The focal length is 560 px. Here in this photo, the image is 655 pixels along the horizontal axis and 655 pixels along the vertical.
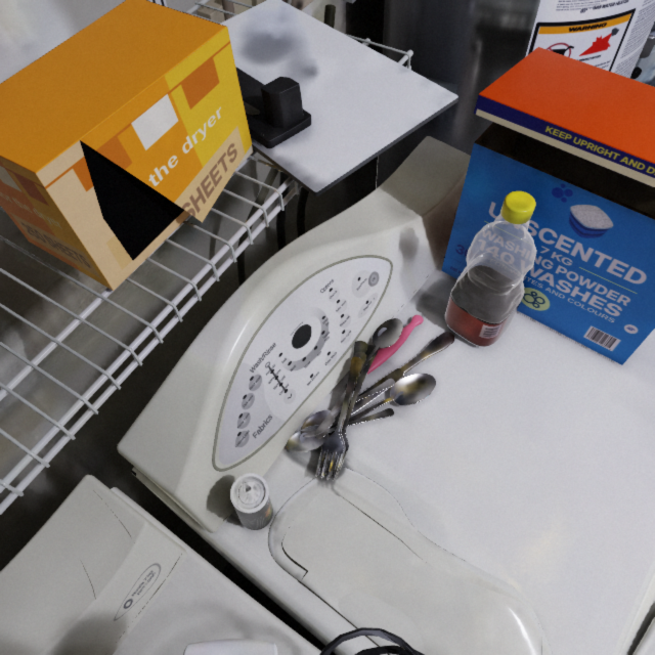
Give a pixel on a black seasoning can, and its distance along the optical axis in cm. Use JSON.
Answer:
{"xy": [245, 504], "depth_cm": 58.5}

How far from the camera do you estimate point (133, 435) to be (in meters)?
0.632

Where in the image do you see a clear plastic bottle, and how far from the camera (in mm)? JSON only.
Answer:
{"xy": [480, 295], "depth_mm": 708}

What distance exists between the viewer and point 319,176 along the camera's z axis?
0.517 meters

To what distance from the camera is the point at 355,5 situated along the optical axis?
1.099 meters

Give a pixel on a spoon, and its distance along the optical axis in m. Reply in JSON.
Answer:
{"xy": [386, 337], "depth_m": 0.785}

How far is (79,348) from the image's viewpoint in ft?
2.860

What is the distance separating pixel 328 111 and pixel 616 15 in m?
0.552

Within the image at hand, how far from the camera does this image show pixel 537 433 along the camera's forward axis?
2.355 feet

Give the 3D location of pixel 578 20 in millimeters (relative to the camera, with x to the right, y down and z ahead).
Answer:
(368, -449, 813)

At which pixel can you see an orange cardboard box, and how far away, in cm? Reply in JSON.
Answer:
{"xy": [80, 140], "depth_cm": 37.5}

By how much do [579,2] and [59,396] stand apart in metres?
0.977

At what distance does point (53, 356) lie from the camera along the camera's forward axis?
2.729ft

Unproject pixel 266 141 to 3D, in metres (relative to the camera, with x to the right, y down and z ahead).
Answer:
(-0.059, -0.179, 0.535)

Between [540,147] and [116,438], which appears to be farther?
[116,438]

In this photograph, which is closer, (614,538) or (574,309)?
(614,538)

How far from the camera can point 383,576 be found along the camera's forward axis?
2.033ft

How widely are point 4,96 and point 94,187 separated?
3.83 inches

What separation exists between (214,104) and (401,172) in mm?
468

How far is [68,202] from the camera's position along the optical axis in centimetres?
38.8

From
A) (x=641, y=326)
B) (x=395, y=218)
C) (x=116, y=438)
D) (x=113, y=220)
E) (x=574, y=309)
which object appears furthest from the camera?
(x=116, y=438)
